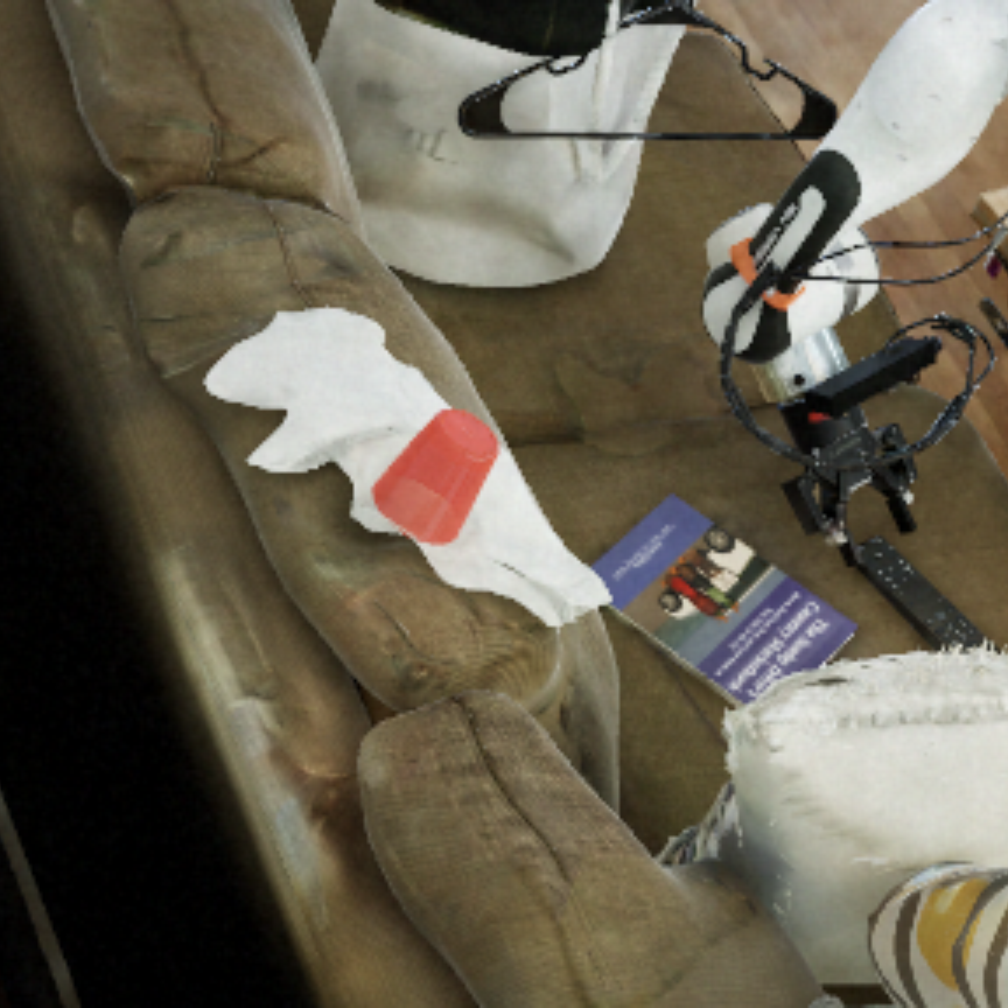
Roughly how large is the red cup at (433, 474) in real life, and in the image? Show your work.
True size ≈ 10.4 cm
Opposite edges: (403, 535), (465, 411)
Apparent size = √((465 − 403)² + (535 − 411)²) = 139 px
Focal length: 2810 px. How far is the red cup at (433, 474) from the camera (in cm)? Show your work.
Distance = focal length × true size ÷ apparent size = 2810 × 10.4 ÷ 139 = 210.2 cm
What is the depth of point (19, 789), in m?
2.657
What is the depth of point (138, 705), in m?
2.230
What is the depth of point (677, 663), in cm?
264.1
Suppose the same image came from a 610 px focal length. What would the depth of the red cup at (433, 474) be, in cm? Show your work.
Distance = focal length × true size ÷ apparent size = 610 × 10.4 ÷ 139 = 45.6 cm
